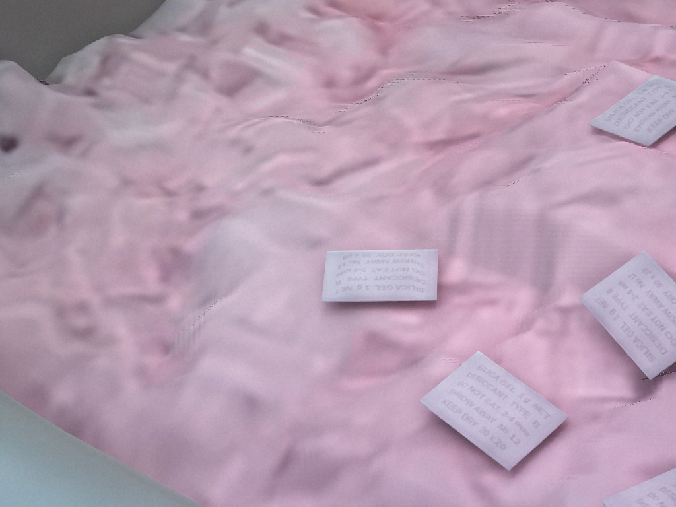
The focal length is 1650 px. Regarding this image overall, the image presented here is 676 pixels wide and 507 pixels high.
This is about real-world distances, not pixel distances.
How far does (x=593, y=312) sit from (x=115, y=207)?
151 millimetres

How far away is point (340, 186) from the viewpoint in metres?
0.475

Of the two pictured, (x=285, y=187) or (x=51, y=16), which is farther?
(x=51, y=16)

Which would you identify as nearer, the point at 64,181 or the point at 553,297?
the point at 553,297

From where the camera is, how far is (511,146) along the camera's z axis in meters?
0.456

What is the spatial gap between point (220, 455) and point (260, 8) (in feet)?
0.632

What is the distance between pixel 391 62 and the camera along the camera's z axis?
540mm

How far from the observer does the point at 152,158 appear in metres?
0.496

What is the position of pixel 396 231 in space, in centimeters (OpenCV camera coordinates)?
(1.6, -0.6, 45.3)

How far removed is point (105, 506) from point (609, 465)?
0.155 metres

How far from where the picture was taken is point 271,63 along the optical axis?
0.530m

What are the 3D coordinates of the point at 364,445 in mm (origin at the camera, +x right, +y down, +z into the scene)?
(7, 47, 402)

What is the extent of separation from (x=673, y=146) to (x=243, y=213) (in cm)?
12.1

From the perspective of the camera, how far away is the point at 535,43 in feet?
1.691

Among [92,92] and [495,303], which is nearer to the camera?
[495,303]

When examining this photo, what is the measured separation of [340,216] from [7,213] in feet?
0.318

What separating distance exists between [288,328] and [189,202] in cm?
6.7

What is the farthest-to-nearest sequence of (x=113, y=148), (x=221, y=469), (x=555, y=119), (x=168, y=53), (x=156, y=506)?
(x=168, y=53) → (x=113, y=148) → (x=555, y=119) → (x=221, y=469) → (x=156, y=506)

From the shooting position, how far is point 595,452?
37.2 centimetres

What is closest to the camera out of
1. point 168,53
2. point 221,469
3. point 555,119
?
point 221,469

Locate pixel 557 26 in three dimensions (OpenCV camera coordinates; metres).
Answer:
(0.070, -0.073, 0.527)

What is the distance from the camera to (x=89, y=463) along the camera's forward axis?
254 mm

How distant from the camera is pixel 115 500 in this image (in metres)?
0.247
